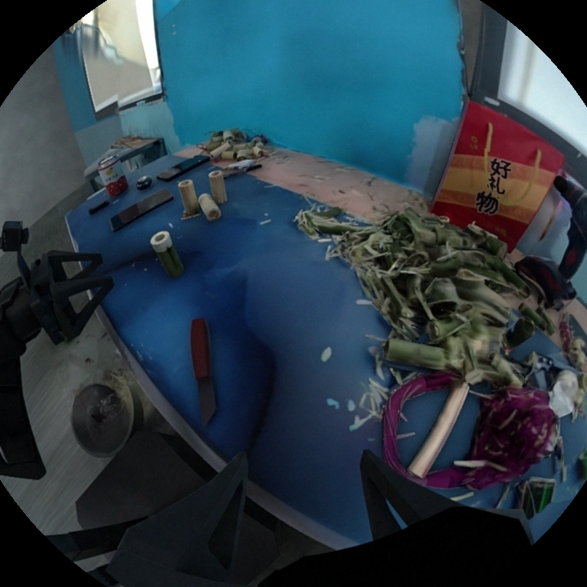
### Kindly provide the distance between the red paper gift bag at [493, 171] and the spot at pixel [358, 240].
approximately 0.296 meters

### Kindly provide the distance between the curved purple band at [461, 476] and the spot at pixel [381, 377].
approximately 0.141 meters

### Kindly provide the distance between the spot at pixel [303, 494] and the spot at pixel [280, 434].
approximately 0.063 meters

### Kindly provide the distance between the spot at pixel [300, 387] and the spot at pixel [110, 392].
approximately 1.181 meters

### I'm checking: the curved purple band at [461, 476] further than 0.08 meters from the camera? Return a boolean.
true

### Which of the red paper gift bag at [493, 171] and the spot at pixel [84, 358] is at the front, depth-wise?
the red paper gift bag at [493, 171]

